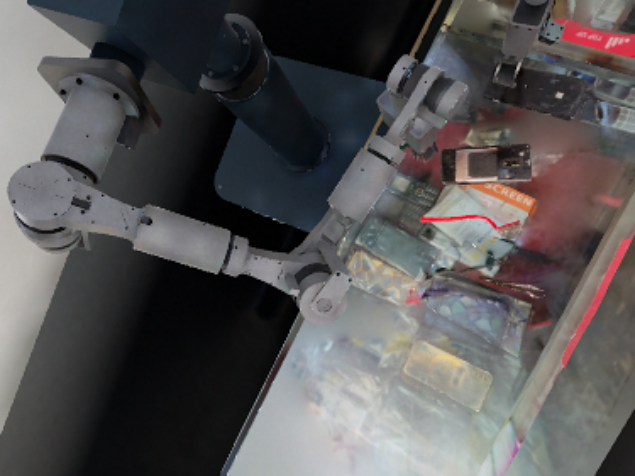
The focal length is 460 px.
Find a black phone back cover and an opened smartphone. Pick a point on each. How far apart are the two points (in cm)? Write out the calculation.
Black phone back cover: pixel (556, 87), depth: about 85.6 cm
Opened smartphone: pixel (517, 165), depth: about 86.5 cm
Offset in the image plane: about 15.7 cm
Depth offset = 86.5 - 85.6 = 0.9 cm
Total distance = sqrt(offset in the image plane^2 + depth offset^2) = sqrt(15.7^2 + 0.9^2) = 15.7 cm
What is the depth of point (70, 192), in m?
0.552
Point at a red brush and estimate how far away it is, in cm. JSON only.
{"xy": [512, 229], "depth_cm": 85.9}
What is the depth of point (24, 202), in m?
0.533
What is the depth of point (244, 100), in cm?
100.9
